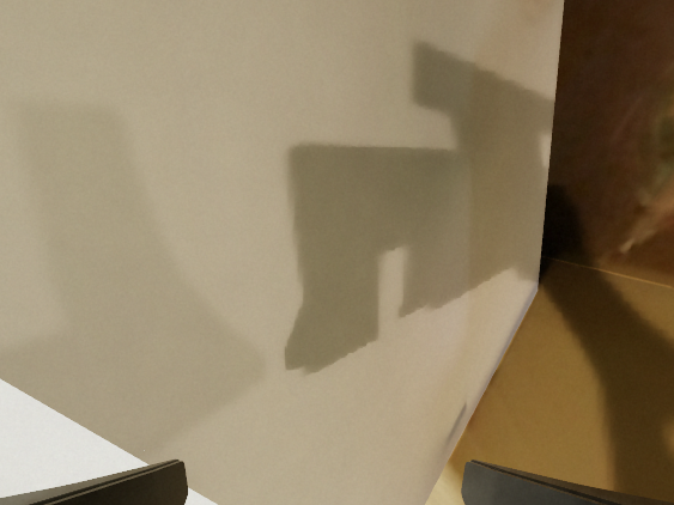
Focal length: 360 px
The distance between the lens and pixel (505,498) is eight centimetres.
The distance between the lens and pixel (508,473) is eight centimetres.
The distance between the lens and pixel (485,500) is eight centimetres.
The distance between the lens and pixel (104,488) is six centimetres.
The distance between the lens and pixel (544,478) is seven centimetres.
The distance between the lens and pixel (150,482) is seven centimetres.
